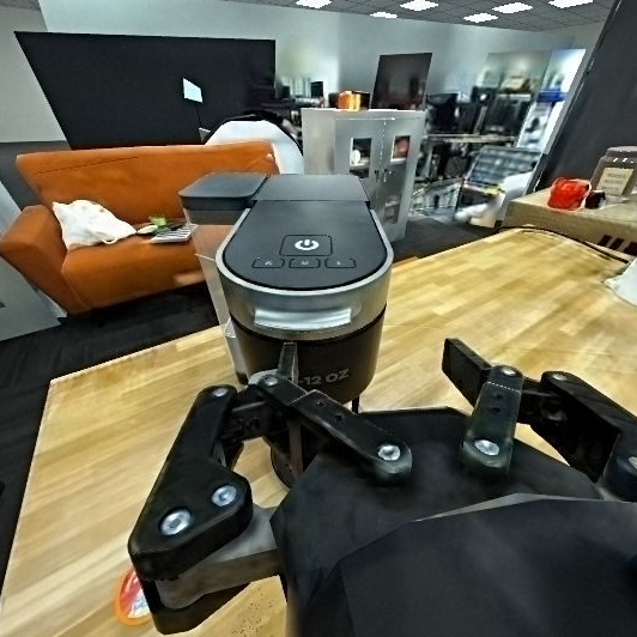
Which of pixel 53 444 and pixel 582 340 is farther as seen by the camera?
pixel 582 340

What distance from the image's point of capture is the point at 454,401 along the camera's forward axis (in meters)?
0.434

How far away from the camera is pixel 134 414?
0.447 m

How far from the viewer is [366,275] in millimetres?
156

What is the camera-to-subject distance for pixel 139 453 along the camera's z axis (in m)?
0.400

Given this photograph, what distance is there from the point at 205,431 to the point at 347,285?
3.77 inches

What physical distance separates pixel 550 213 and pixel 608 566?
1436 millimetres

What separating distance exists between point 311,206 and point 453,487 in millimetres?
243

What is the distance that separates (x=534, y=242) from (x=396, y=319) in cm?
73.6

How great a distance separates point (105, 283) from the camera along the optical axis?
5.183 feet

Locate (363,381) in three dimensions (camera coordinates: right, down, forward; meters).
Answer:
(0.039, 0.048, 0.214)

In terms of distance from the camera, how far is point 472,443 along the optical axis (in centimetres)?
7.1

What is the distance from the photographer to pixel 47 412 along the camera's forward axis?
1.503 ft

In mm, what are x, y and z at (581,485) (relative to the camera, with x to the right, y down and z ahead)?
(67, 42, 65)

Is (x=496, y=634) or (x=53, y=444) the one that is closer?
(x=496, y=634)

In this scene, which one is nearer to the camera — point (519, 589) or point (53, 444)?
point (519, 589)

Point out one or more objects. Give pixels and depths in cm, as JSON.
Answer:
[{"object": "cloth bag", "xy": [102, 235], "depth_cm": 164.7}, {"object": "red container", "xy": [560, 188], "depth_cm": 95.0}, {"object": "water tank lid", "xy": [200, 193], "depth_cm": 29.0}]

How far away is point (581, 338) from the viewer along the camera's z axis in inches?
21.00
